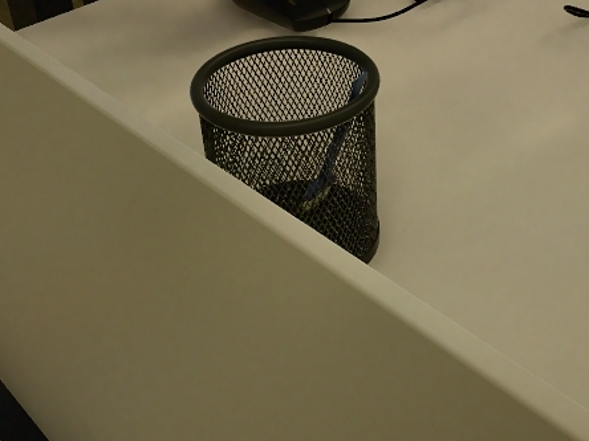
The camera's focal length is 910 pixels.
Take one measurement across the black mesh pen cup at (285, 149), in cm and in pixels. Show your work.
True size ≈ 7.9 cm
Opposite edges: (204, 149), (375, 150)
Size in the image = √((375 − 204)² + (150 − 149)²) = 171 px
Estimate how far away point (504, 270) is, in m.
0.447
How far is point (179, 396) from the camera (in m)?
0.265
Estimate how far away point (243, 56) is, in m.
0.450
